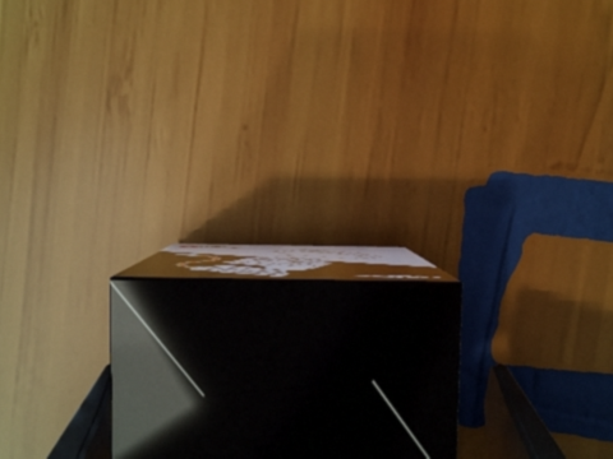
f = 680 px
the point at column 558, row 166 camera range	17 centimeters.
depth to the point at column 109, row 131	17 centimeters.
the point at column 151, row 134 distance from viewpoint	17 centimeters.
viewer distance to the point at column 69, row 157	17 centimeters.
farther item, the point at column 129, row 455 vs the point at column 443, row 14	The point at column 443, row 14.
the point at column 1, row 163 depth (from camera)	17 centimeters.
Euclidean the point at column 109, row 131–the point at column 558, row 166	11 centimeters.
